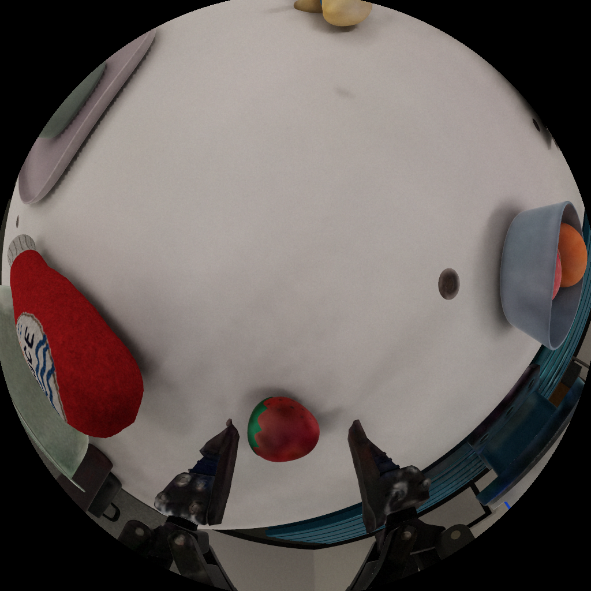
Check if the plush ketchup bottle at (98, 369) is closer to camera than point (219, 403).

Yes

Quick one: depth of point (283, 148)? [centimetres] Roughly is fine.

9 centimetres

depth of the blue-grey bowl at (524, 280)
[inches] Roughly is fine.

3 inches

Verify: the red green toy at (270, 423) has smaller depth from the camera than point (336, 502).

Yes

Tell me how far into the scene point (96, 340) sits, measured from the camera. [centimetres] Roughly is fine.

8 centimetres

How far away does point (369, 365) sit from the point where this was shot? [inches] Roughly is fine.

5 inches

